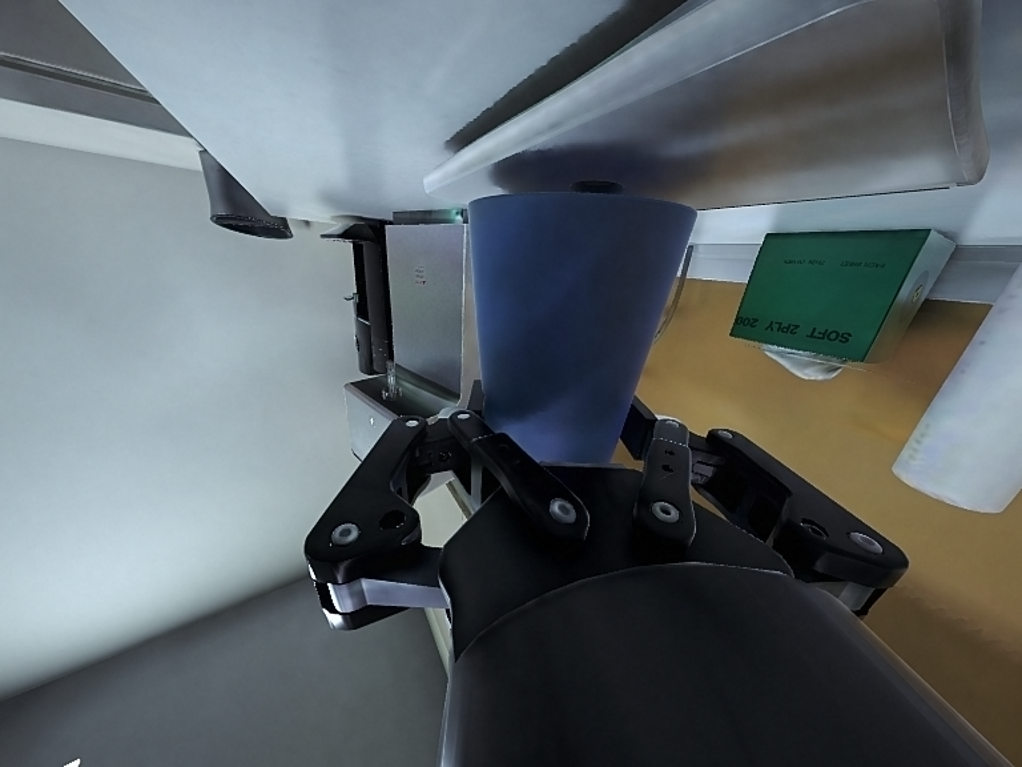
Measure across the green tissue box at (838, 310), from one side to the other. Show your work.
Physical size ≈ 11.5 cm
Edges: (829, 356), (854, 230)
Size in the image = √((854 − 829)² + (356 − 230)²) = 128 px
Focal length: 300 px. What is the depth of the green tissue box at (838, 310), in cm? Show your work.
Distance from the camera = focal length × physical size ÷ size in the image = 300 × 11.5 ÷ 128 = 27.0 cm
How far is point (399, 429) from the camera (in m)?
0.105
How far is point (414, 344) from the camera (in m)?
0.478
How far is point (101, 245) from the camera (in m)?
0.887
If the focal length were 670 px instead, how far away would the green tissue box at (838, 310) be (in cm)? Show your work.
Distance from the camera = focal length × physical size ÷ size in the image = 670 × 11.5 ÷ 128 = 60.2 cm
